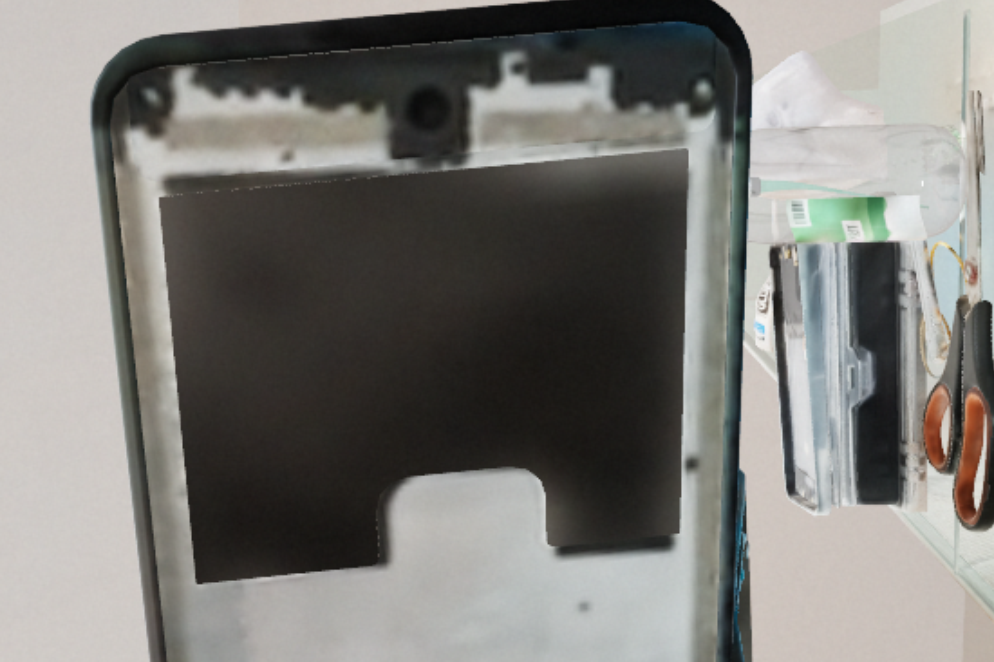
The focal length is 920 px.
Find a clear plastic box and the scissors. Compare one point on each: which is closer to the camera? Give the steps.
Clear plastic box: pixel (855, 322), depth ≈ 51.8 cm
Scissors: pixel (973, 380), depth ≈ 43.0 cm
Depths: 43.0 < 51.8
Closer: scissors
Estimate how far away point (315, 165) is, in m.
0.098
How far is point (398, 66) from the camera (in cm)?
9.7
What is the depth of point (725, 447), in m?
0.110
